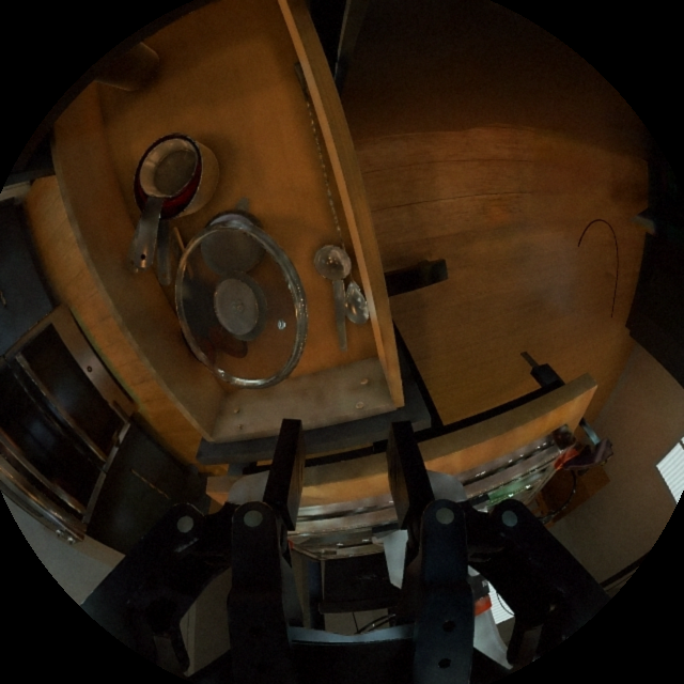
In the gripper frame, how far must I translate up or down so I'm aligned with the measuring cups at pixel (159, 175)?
5.9 inches up.
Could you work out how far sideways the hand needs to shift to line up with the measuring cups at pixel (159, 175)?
7.1 inches to the left.
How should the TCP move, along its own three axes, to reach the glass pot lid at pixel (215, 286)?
5.3 inches to the left / 0.9 inches up / 6.7 inches forward.
